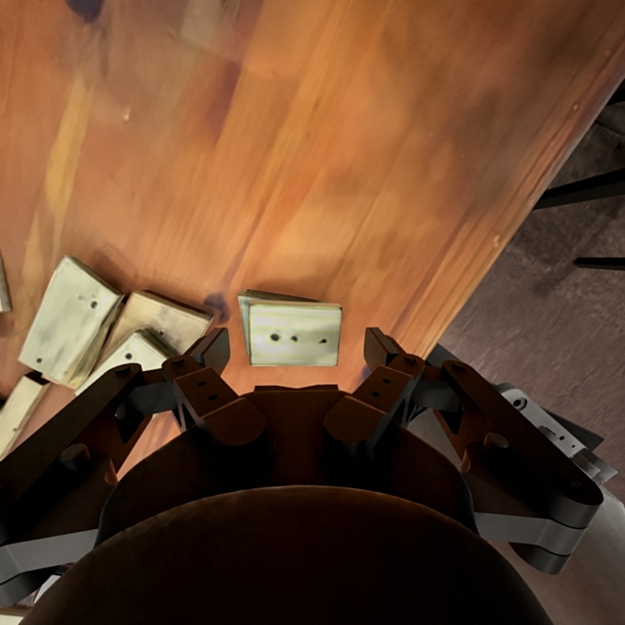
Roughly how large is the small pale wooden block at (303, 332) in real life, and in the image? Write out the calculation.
Actual size ≈ 6.4 cm
Opposite edges: (248, 332), (340, 332)
Apparent size = 340 - 248 = 92 px
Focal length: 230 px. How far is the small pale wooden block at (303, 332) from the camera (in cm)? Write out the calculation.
Distance from the camera = focal length · actual size / apparent size = 230 · 6.4 / 92 = 16.0 cm
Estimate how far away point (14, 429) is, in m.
0.207
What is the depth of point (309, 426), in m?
0.068
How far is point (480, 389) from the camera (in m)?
0.085
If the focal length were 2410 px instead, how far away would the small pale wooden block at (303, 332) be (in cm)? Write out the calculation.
Distance from the camera = focal length · actual size / apparent size = 2410 · 6.4 / 92 = 167.7 cm
